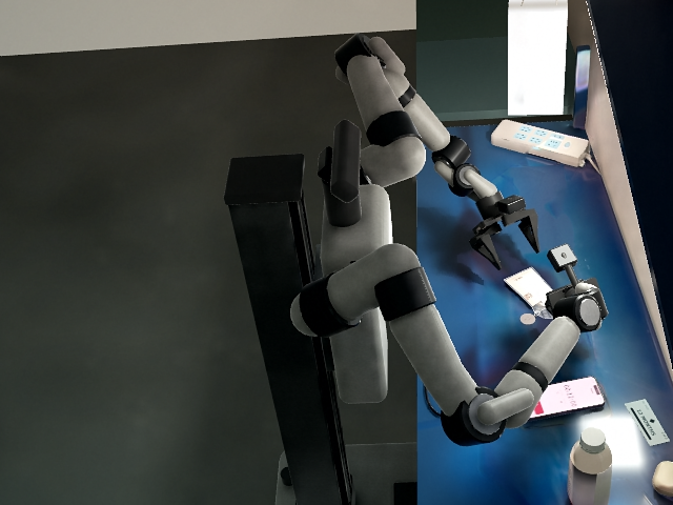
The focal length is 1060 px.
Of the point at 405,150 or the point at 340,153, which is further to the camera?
the point at 405,150

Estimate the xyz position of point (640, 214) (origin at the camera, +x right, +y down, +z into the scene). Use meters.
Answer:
(0.390, -0.049, 1.356)

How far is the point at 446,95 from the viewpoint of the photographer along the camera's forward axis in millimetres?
2706

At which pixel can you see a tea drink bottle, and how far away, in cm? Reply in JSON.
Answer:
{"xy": [597, 467], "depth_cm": 167.4}

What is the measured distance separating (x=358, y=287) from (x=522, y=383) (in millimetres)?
304

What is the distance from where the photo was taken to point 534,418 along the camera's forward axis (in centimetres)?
191.7

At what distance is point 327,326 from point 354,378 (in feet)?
0.92

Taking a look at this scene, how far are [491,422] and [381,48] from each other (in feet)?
2.61

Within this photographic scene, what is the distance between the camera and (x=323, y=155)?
174.0 cm

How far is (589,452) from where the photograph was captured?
5.470 feet

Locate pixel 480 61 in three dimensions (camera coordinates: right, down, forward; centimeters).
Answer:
(38.0, -50.5, 280.3)

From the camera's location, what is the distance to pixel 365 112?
6.413 feet

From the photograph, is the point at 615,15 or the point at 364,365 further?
the point at 364,365

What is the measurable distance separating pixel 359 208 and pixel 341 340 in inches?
10.26

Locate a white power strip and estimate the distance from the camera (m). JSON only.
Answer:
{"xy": [523, 136], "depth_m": 2.494}

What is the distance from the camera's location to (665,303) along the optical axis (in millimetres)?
1238

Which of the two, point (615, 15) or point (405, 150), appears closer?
point (615, 15)

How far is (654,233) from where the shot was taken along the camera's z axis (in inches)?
52.25

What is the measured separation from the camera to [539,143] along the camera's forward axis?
246.7 centimetres
